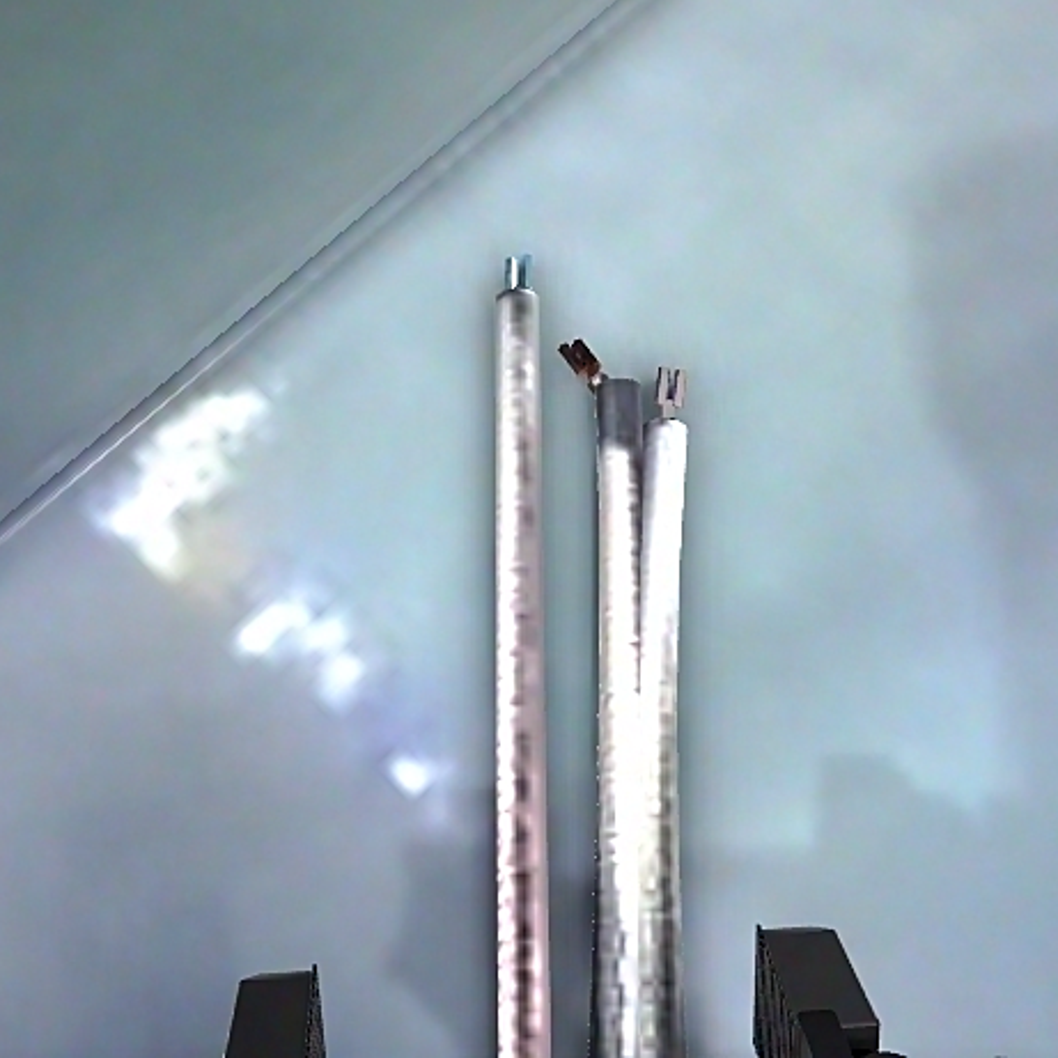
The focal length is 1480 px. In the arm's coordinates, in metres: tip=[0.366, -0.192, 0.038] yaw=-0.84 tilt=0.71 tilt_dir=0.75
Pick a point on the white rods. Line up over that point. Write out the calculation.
White rods: pixel (655, 763)
Spot straight below the gripper: (531, 1009)
Offset right in the picture ≈ 0.023 m
Offset up in the picture ≈ 0.036 m
Picture right, in the arm's axes = (cos(yaw), sin(yaw)) = (cos(-0.84), sin(-0.84)) = (0.667, -0.745)
Picture up, in the arm's axes = (-sin(yaw), cos(yaw)) = (0.745, 0.667)
Move = offset right × picture right + offset up × picture up = 0.023 × (0.667, -0.745) + 0.036 × (0.745, 0.667) = (0.042, 0.007) m
Goal = tip + move = (0.366, -0.192) + (0.042, 0.007) = (0.408, -0.185) m
Distance to move = √(0.042² + 0.007²) = 0.043 m
Lined up before the move (within 0.02 m)? 0.043 ≥ 0.02, so no
